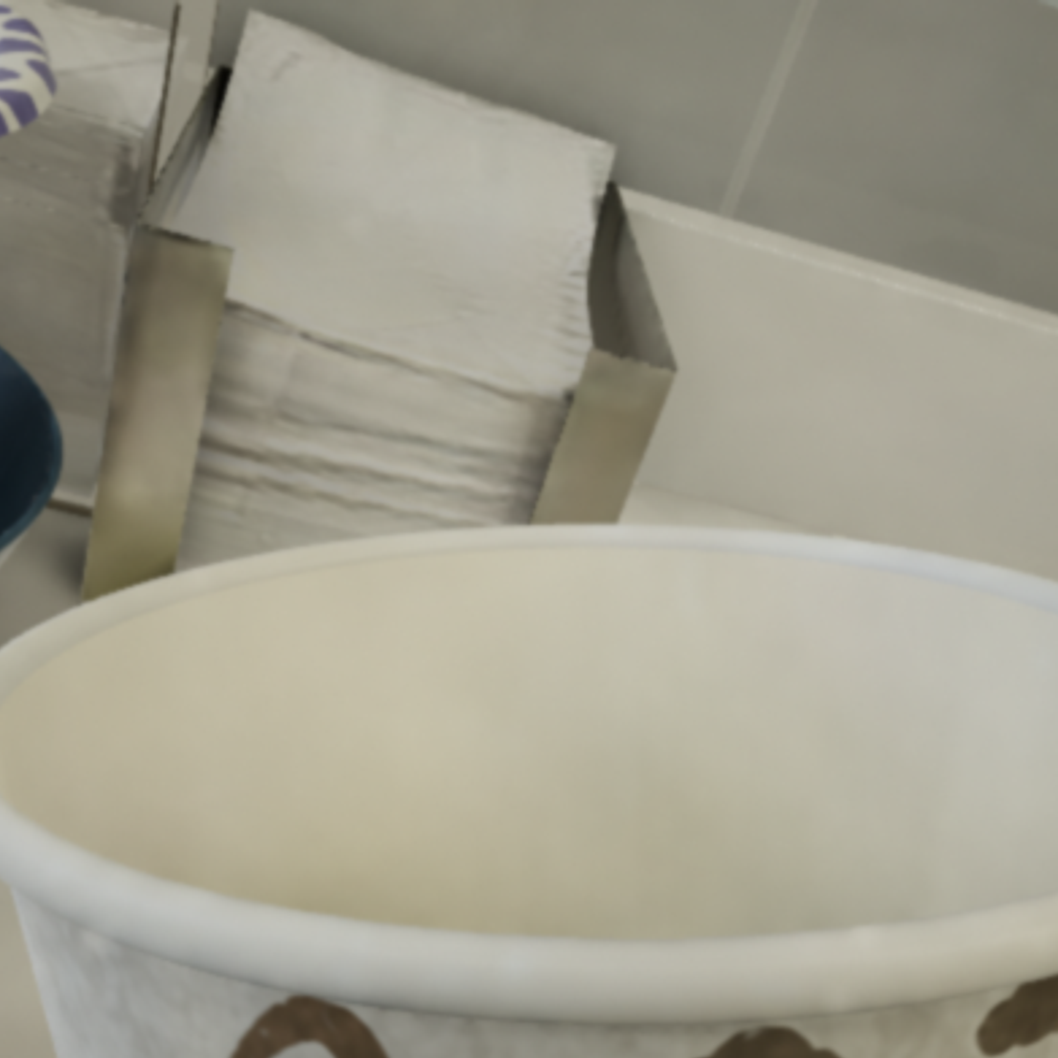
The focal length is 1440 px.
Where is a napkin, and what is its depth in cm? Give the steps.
Position in the image: (312, 144)
Edge pixels: (205, 150), (586, 288)
Size in the image = √((586 - 205)² + (288 - 150)²) = 405 px
Real size ≈ 12.5 cm
Depth = focal length · real size / size in the image = 1440 · 12.5 / 405 = 44.4 cm
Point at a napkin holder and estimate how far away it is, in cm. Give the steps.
Position in the image: (155, 423)
Edge pixels: (119, 328), (215, 342)
Size in the image = √((215 - 119)² + (342 - 328)²) = 97 px
Real size ≈ 2.4 cm
Depth = focal length · real size / size in the image = 1440 · 2.4 / 97 = 35.6 cm
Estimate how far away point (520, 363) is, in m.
0.40
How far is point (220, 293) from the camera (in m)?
0.35
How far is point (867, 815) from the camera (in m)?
0.14
